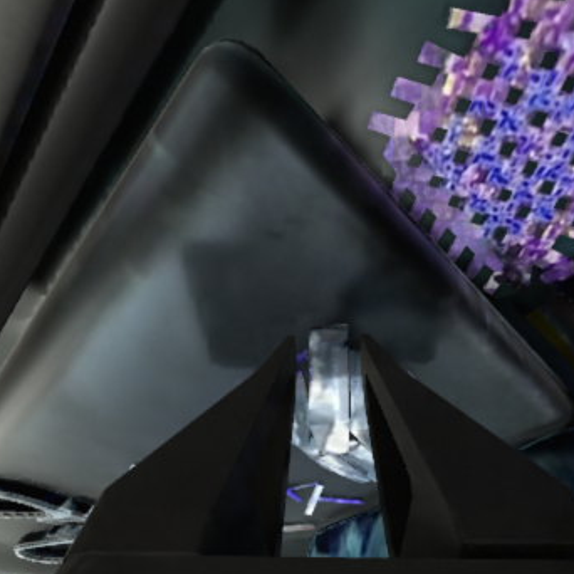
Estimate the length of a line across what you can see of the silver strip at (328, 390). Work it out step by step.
Actual span ≈ 2.0 cm
Opposite edges: (309, 390), (349, 390)
Apparent span = 349 - 309 = 40 px
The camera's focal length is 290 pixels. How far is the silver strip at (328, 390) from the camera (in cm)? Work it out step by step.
Distance = focal length * actual span / apparent span = 290 * 2.0 / 40 = 14.5 cm
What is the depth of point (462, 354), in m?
0.138
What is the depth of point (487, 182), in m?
0.296
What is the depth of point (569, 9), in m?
0.232
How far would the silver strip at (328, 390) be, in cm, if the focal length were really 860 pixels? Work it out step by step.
Distance = focal length * actual span / apparent span = 860 * 2.0 / 40 = 43.0 cm
